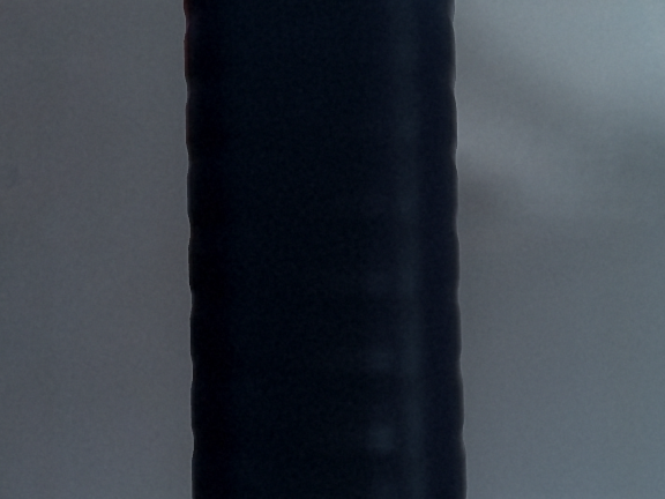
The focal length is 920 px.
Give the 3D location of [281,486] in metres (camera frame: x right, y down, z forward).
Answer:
(-0.005, 0.022, 0.085)

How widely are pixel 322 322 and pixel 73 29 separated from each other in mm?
131

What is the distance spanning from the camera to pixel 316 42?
8.7cm

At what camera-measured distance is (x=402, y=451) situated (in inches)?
3.34

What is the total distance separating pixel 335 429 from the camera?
85mm

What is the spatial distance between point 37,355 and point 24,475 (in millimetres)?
24

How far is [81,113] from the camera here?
192 millimetres

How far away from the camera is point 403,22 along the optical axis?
87mm

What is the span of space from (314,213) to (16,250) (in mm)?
123

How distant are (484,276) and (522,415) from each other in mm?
28

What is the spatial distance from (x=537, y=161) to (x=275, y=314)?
0.107 metres

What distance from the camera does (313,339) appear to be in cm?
8.6

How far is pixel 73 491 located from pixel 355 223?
12.6 centimetres

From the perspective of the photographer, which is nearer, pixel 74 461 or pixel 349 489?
pixel 349 489

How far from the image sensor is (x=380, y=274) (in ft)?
0.280

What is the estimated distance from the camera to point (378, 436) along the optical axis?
0.084 meters

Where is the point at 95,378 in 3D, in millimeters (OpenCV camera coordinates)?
(-48, 26, 188)

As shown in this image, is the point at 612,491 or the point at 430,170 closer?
the point at 430,170

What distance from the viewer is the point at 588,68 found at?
18.0 centimetres

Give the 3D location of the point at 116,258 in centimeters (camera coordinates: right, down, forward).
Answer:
(-4.4, 0.2, 18.9)
